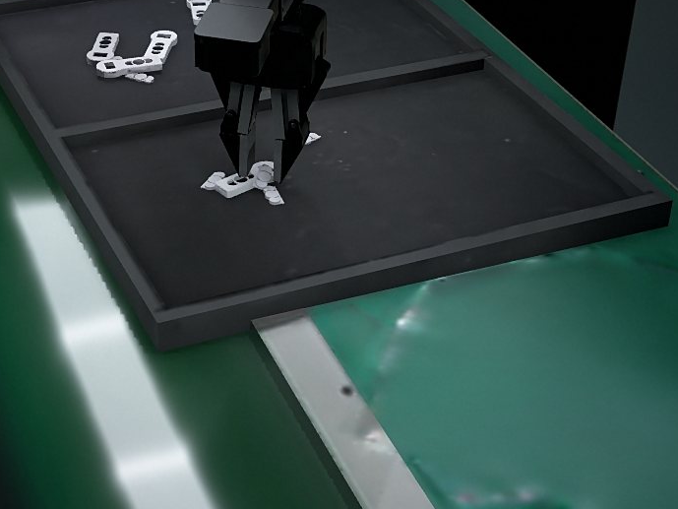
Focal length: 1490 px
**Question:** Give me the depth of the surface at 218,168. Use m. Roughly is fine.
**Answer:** Somewhere near 1.2 m.

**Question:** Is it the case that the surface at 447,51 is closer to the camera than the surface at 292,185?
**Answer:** no

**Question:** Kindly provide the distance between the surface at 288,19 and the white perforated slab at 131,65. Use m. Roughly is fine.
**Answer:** Best guess: 0.3 m.

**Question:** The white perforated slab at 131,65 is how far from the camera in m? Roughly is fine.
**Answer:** Depth: 1.3 m.

